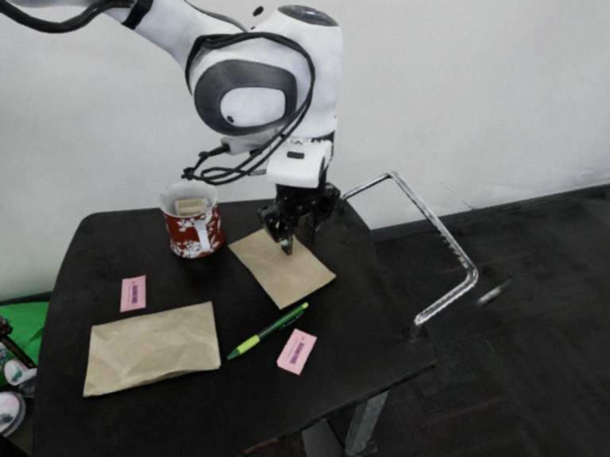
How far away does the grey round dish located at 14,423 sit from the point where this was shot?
Estimated at 1.408 metres.
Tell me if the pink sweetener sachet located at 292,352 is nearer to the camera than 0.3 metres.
Nope
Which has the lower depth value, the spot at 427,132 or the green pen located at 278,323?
That's the green pen located at 278,323.
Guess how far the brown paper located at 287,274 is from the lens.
The depth is 0.651 metres.
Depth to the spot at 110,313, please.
Depth: 0.591 metres.
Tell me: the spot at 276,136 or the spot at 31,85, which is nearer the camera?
The nearer one is the spot at 276,136.
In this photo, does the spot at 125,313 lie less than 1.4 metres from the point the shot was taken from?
Yep
